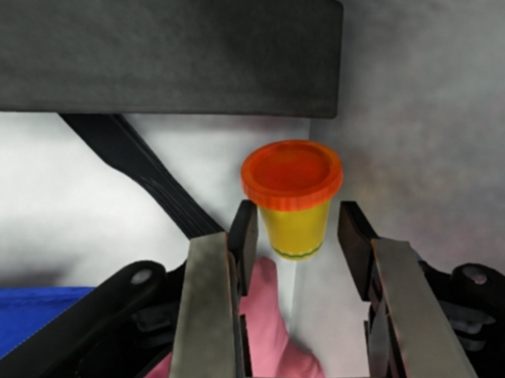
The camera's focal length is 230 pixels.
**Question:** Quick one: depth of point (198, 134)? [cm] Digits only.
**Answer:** 10.6

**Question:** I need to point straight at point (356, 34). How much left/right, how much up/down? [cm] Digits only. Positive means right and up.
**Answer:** (2.7, 8.4)

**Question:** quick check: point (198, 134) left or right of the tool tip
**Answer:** left

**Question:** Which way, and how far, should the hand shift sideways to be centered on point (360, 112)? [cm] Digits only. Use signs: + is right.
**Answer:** 3.1

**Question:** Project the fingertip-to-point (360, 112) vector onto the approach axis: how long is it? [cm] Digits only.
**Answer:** 1.8

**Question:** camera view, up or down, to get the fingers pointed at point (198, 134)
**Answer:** up

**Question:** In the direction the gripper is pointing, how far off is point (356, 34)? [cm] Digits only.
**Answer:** 2.5

